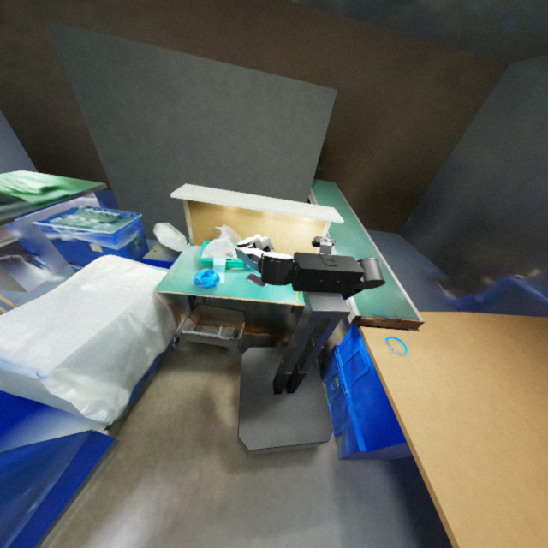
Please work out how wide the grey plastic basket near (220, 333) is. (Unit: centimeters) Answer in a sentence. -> That'd be about 33.0 centimetres.
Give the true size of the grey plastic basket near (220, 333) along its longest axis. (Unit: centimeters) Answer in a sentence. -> I make the grey plastic basket near (220, 333) about 48.1 centimetres.
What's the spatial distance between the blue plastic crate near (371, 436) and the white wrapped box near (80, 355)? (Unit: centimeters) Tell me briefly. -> 150.7 centimetres or so.
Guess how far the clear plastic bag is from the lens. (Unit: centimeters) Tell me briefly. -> 137.9 centimetres or so.
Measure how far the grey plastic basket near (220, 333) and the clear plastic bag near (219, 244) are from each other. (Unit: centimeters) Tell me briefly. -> Looks like 80.9 centimetres.
